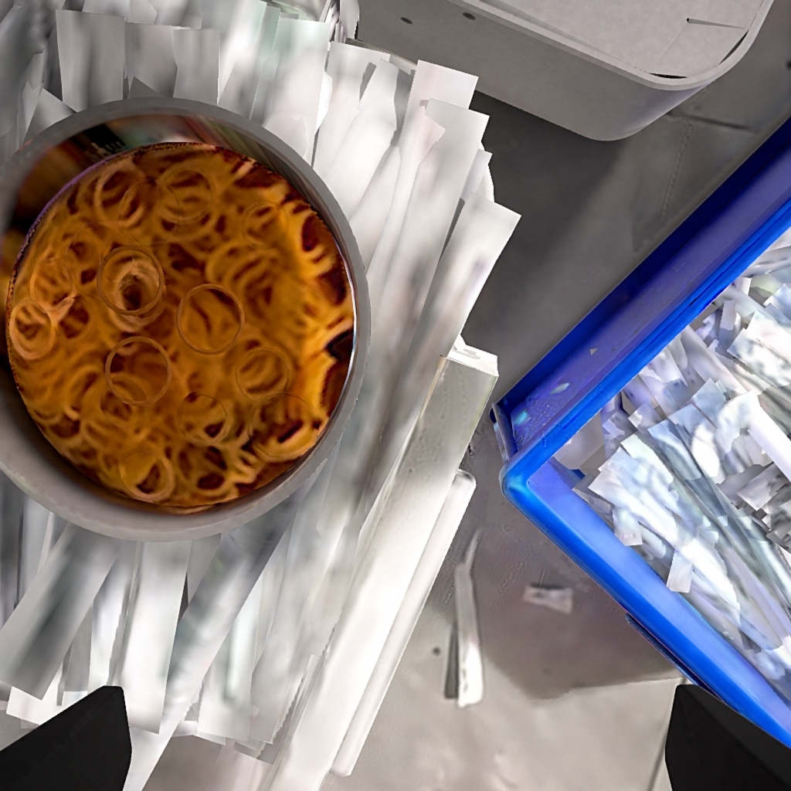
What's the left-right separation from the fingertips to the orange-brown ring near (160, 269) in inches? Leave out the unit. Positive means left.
2.9

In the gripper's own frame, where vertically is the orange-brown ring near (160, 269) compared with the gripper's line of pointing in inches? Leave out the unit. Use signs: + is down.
-1.7

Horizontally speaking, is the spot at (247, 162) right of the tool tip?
No.

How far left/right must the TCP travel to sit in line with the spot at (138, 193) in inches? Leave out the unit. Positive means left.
3.3

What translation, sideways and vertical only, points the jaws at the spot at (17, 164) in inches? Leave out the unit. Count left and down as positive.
4.6, -2.9

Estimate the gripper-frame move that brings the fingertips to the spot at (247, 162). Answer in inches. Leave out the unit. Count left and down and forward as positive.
2.0, -2.9, 5.9

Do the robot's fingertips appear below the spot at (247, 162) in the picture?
Yes.

